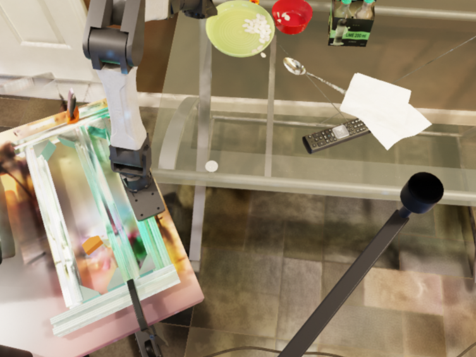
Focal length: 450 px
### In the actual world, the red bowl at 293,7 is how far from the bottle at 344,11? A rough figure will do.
20 cm

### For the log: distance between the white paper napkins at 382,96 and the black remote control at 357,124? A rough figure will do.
14 cm

